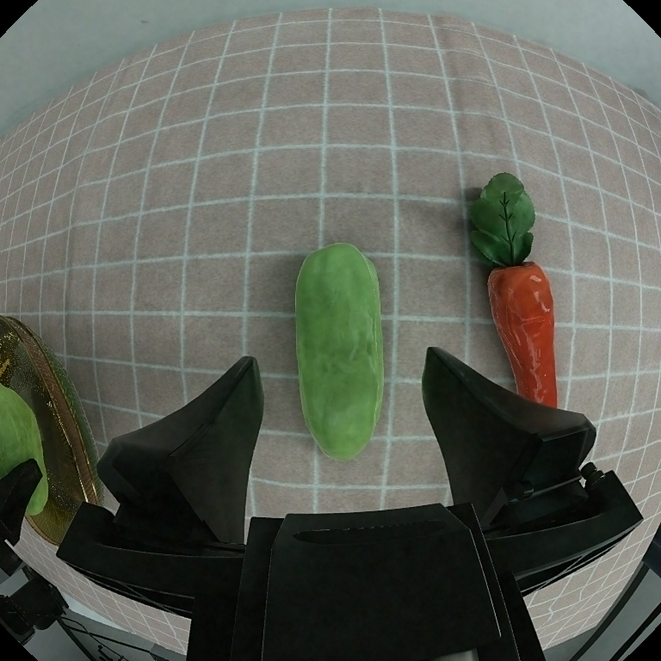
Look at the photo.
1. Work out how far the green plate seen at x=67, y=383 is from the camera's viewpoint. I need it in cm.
Roughly 17.6 cm.
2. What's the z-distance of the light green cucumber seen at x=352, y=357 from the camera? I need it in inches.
That's 5.6 in.
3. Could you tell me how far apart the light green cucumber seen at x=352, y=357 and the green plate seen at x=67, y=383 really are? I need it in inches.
My estimate is 8.8 in.
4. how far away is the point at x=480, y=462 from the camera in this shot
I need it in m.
Its depth is about 0.068 m.
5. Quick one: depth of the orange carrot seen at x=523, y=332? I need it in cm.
About 14.9 cm from the camera.
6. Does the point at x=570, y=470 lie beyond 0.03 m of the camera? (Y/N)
Y
